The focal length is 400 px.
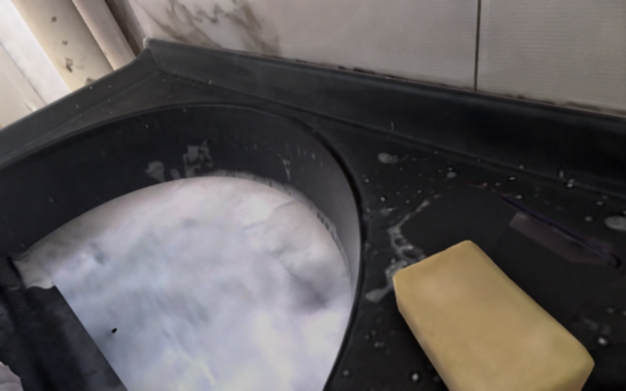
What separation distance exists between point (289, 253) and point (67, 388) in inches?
8.15

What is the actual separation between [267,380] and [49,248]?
1.111 feet

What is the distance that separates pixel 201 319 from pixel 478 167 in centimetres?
25.6

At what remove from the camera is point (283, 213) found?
423mm

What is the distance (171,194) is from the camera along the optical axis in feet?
1.63

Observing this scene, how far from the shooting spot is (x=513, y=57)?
244 millimetres

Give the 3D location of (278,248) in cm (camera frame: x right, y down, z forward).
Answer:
(-3.4, 5.2, 38.6)

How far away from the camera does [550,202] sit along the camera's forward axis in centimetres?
23.8

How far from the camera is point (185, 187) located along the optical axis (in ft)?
1.64

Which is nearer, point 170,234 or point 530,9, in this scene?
point 530,9

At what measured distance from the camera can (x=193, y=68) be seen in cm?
50.4

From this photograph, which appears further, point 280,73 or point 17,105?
point 17,105

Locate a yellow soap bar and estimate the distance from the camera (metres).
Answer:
[439, 294], 0.175 metres

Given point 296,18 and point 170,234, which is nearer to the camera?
point 296,18

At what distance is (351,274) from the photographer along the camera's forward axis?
31.6cm

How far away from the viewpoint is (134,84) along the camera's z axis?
0.55 metres

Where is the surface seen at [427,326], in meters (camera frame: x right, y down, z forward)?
(0.048, 0.055, 0.167)

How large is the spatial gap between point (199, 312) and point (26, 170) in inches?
11.48
